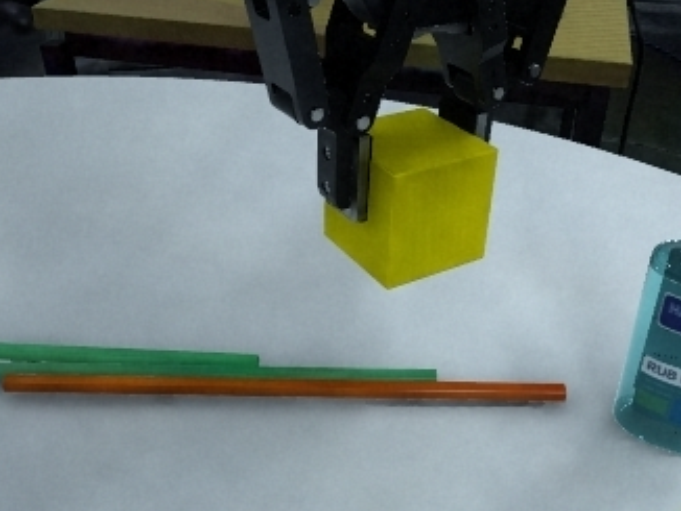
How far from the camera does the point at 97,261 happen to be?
1.487ft

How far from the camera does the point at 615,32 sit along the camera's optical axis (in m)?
0.788

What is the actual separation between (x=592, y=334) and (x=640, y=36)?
2.512 feet

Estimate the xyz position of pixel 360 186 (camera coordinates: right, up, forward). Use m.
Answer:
(0.007, 0.026, 0.307)

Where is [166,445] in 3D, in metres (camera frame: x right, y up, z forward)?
(-0.072, -0.078, 0.341)

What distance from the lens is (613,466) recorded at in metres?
0.333

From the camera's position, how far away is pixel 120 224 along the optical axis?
48.6 cm

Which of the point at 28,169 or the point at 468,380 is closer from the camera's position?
the point at 468,380

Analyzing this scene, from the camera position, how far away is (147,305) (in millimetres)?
420

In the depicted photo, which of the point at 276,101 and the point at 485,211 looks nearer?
the point at 276,101

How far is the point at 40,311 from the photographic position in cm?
41.5

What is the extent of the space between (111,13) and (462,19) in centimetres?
61.5

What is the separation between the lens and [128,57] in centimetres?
85.9

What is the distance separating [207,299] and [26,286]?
0.318ft

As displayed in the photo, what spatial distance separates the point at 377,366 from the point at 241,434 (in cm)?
7.3

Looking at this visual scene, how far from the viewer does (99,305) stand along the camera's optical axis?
42.0 centimetres

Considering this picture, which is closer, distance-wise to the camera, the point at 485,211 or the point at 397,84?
the point at 485,211

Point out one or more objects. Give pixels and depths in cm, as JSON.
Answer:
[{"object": "orange stick", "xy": [450, 388], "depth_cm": 35.9}, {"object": "yellow cube", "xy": [418, 217], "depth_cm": 30.9}]
